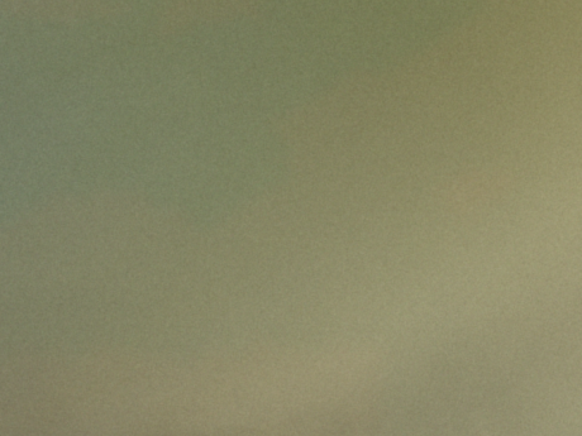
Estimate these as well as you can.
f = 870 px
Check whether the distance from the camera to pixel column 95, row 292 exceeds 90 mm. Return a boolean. true
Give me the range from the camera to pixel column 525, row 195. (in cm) Around 23.6 cm.
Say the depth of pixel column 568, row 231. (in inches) 9.1 in from the camera.
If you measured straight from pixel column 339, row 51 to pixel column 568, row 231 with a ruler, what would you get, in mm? 79 mm
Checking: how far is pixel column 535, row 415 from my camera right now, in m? About 0.205 m.
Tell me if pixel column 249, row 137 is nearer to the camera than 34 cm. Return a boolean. true
